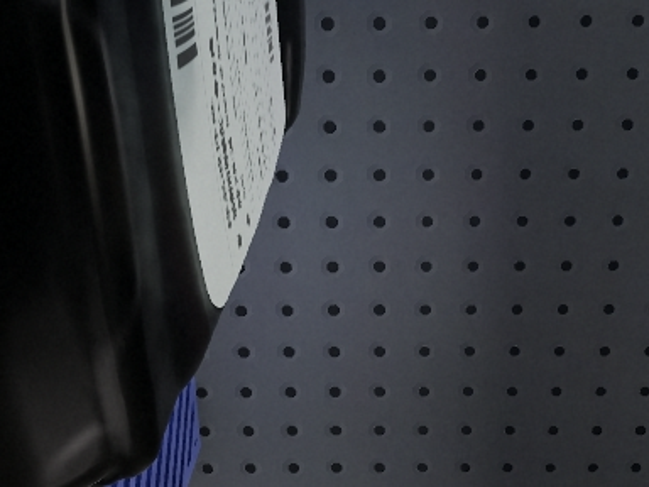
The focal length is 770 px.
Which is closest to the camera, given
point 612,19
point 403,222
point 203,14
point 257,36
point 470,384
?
point 203,14

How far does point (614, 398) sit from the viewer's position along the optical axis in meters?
0.429

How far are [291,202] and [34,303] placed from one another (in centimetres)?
30.2

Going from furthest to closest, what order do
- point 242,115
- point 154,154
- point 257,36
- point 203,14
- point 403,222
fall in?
1. point 403,222
2. point 257,36
3. point 242,115
4. point 203,14
5. point 154,154

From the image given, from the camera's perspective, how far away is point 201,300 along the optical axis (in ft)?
0.453

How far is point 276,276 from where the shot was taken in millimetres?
417

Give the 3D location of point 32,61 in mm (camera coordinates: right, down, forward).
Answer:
(-34, -21, 92)

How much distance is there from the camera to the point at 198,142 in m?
0.138

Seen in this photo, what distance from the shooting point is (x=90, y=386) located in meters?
0.111

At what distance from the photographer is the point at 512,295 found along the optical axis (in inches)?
16.25

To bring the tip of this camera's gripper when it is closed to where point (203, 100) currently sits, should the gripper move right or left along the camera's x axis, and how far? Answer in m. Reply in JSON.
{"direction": "left", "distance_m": 0.029}

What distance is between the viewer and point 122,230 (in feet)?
0.346

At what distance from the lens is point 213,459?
17.89 inches

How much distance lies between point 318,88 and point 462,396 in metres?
0.190

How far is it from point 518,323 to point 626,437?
0.097 metres

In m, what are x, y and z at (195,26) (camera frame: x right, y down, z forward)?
(-0.023, -0.038, 0.137)

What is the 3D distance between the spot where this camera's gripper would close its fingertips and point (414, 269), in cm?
33.7

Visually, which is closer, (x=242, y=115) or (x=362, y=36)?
(x=242, y=115)

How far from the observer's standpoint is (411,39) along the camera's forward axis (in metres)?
0.374

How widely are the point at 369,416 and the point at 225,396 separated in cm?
8.3

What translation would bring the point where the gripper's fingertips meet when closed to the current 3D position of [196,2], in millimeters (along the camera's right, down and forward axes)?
(-29, -47, 61)

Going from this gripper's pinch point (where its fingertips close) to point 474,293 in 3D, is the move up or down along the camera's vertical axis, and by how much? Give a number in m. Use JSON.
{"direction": "down", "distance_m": 0.023}

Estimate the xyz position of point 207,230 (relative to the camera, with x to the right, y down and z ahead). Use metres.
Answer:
(-0.021, -0.002, 0.141)

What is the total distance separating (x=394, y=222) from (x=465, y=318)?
68 millimetres

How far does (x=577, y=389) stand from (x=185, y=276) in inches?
13.72

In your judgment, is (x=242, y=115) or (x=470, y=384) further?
(x=470, y=384)

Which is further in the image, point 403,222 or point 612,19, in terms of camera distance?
point 403,222
